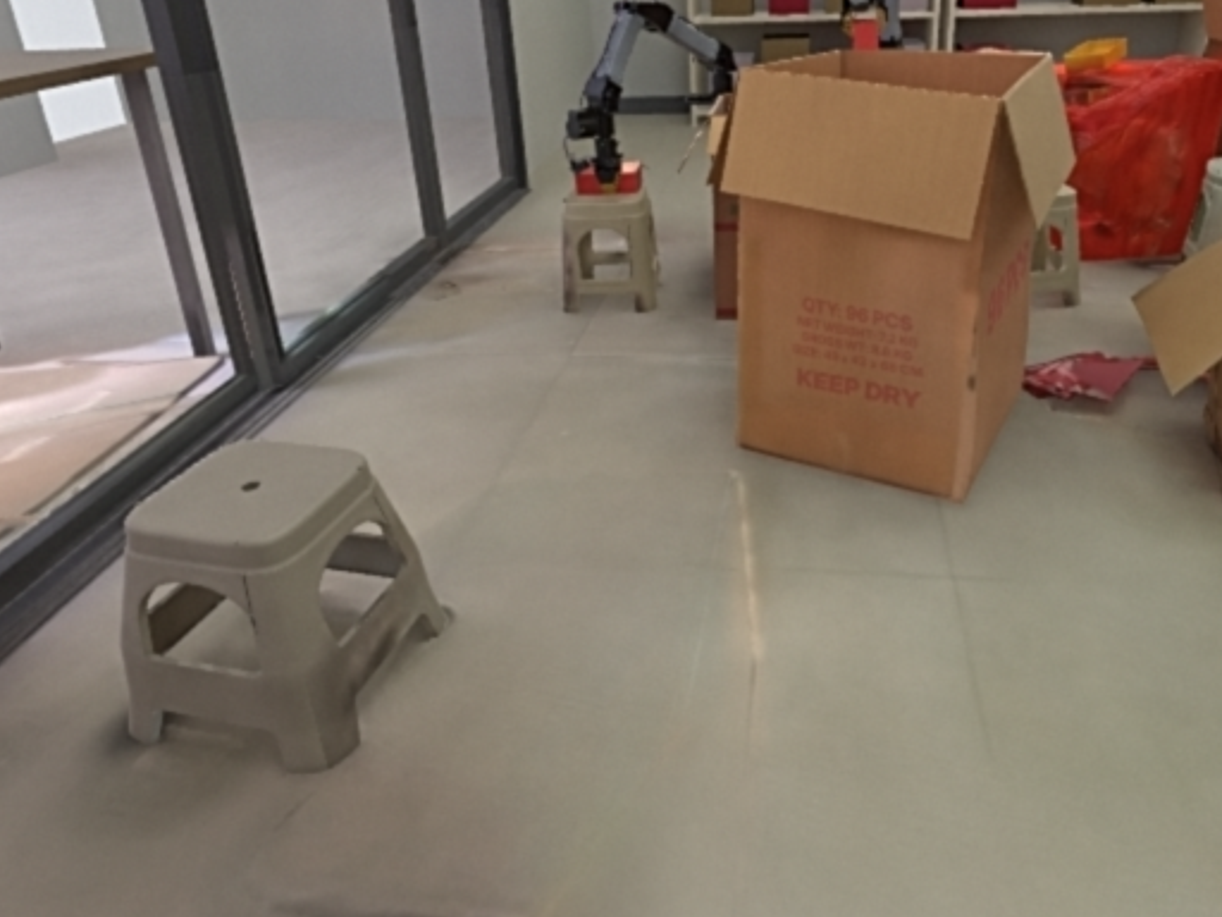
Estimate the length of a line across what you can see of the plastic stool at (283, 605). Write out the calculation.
Actual size ≈ 40.1 cm
Edges: (121, 598), (443, 613)
Apparent size = √((443 - 121)² + (613 - 598)²) = 322 px
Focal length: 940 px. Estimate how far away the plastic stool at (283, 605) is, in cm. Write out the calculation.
Depth = focal length · actual size / apparent size = 940 · 40.1 / 322 = 117.1 cm
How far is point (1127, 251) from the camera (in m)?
2.760
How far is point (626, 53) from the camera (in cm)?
235.7
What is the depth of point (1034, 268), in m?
2.681
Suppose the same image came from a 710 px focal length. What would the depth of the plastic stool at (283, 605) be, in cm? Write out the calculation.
Depth = focal length · actual size / apparent size = 710 · 40.1 / 322 = 88.4 cm
